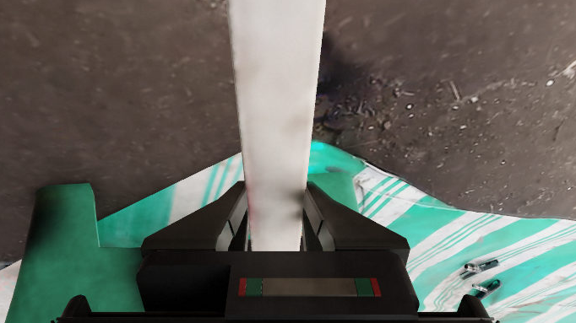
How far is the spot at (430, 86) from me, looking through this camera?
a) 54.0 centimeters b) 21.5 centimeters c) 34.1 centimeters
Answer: c)
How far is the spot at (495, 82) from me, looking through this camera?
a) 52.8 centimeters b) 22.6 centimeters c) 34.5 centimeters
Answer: c)
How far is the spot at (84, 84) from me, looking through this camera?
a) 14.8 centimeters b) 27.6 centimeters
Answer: b)
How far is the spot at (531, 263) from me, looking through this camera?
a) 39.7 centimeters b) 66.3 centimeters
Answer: b)
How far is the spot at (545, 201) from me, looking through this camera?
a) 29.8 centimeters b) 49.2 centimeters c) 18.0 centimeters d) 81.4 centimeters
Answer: b)
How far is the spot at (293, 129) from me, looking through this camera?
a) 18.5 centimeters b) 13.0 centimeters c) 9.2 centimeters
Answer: b)
